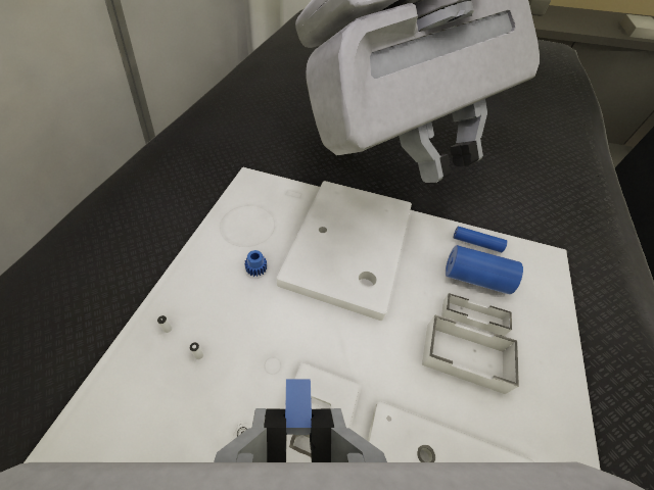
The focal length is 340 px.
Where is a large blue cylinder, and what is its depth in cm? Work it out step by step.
Position in the image: (468, 271)
Endpoints: (480, 285), (489, 253)
Apparent size = sqrt((489 - 480)^2 + (285 - 253)^2) = 33 px
Real size: about 3.2 cm
Depth = focal length * real size / apparent size = 340 * 3.2 / 33 = 33.0 cm
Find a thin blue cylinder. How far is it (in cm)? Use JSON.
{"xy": [463, 232], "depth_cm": 36.2}
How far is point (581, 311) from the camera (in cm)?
32.7
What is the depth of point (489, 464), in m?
0.109
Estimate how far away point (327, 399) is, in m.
0.262
